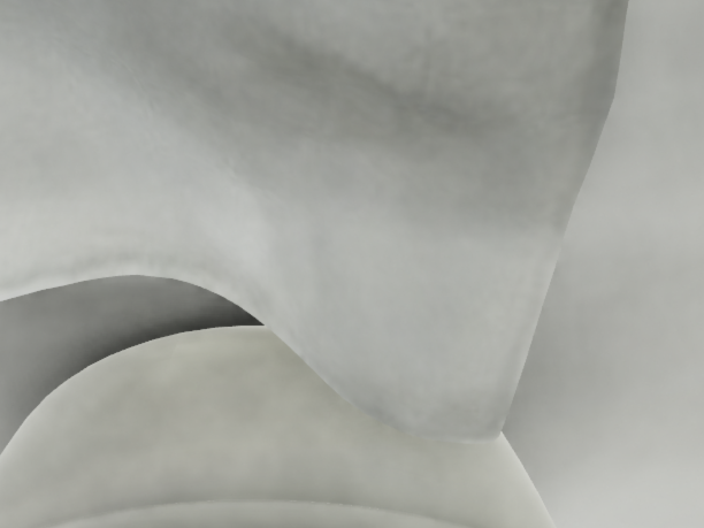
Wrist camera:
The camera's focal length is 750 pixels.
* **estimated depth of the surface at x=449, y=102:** 7.2 centimeters
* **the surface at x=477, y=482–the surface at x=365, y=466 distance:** 2.2 centimeters
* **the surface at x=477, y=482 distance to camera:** 12.4 centimeters
